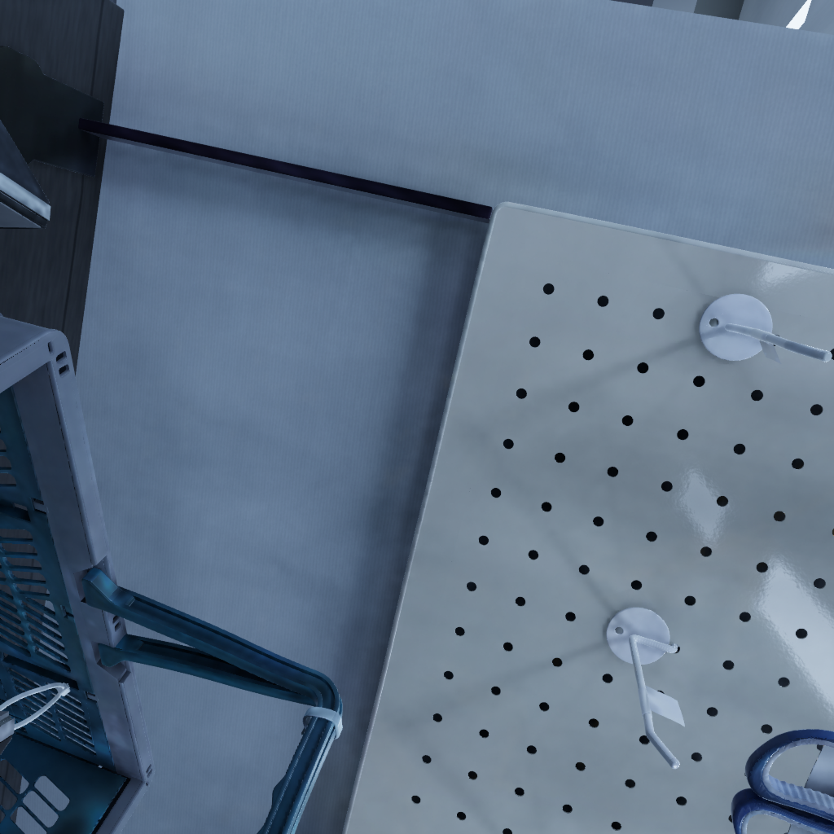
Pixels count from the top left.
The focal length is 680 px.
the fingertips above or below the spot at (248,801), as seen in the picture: Above.
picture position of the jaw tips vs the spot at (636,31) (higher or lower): Lower.
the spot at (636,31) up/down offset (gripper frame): Up: 233 mm.
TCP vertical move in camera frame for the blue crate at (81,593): Down.
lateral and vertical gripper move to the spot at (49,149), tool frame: Left: 126 mm; up: 181 mm.
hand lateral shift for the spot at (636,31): Right: 203 mm.
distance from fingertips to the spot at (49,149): 312 mm.
